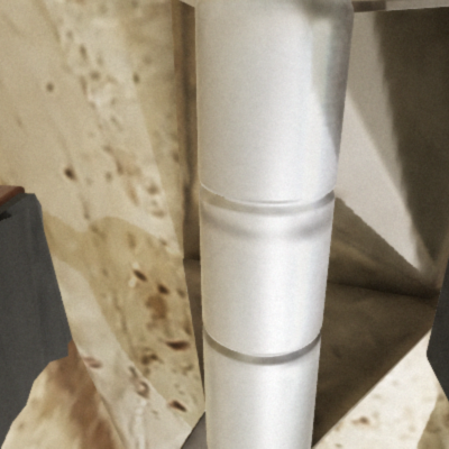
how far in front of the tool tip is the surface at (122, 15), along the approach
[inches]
5.9 in
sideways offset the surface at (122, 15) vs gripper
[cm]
Left: 5.5 cm
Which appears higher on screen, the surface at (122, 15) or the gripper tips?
The surface at (122, 15)
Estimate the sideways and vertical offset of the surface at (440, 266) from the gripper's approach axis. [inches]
Right: 3.1 in / down: 2.3 in
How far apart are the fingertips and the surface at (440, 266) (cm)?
14.5 cm
